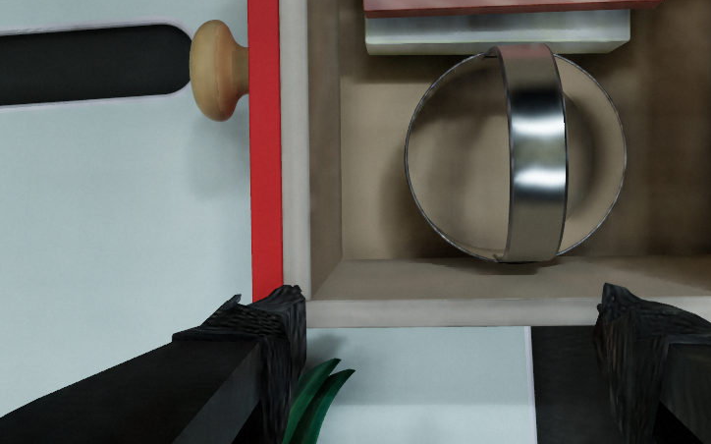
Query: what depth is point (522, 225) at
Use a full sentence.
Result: Point (522, 225) sits 7.1 inches from the camera.
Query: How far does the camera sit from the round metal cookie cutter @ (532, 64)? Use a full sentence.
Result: The image puts the round metal cookie cutter @ (532, 64) at a depth of 7.1 inches.
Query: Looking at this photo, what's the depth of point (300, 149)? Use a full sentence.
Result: The image puts point (300, 149) at a depth of 6.5 inches.
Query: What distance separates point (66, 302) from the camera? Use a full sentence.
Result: The camera is separated from point (66, 302) by 10.4 inches.
